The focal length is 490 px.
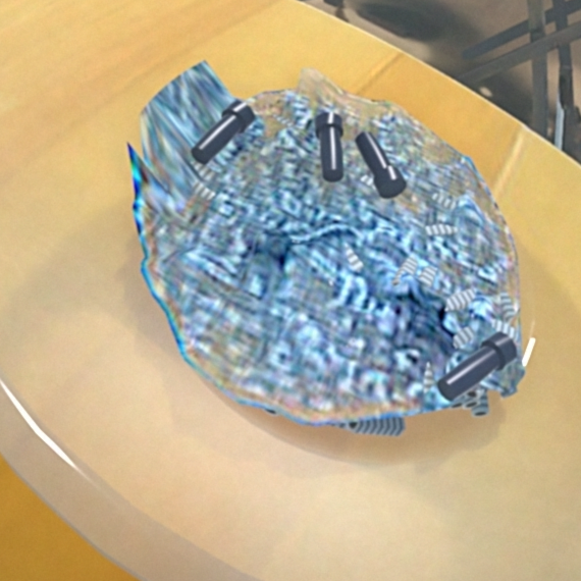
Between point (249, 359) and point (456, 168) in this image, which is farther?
point (456, 168)

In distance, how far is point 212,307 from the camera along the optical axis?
0.085 m

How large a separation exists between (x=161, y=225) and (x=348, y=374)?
44 mm

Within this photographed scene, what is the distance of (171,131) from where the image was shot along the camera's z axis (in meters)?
0.094

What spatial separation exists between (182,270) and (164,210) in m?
0.014

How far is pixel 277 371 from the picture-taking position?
0.268ft

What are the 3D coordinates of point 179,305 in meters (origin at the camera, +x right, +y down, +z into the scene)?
(-0.019, 0.003, 0.084)

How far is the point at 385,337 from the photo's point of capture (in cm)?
8.7

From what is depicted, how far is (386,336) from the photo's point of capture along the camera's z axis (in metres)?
0.087

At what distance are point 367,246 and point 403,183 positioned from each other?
1.6cm

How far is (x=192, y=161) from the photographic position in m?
0.097

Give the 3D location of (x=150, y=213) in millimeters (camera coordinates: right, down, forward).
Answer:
(-26, -14, 89)

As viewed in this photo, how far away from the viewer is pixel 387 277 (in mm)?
93

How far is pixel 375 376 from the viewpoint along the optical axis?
3.29 inches

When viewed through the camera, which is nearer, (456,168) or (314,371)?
(314,371)

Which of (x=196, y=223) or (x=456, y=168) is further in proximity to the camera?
(x=456, y=168)

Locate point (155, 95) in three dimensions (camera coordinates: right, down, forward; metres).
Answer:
(-0.027, -0.039, 0.092)

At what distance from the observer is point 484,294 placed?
96 mm

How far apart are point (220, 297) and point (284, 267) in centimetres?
1.3

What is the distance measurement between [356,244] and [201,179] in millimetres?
34
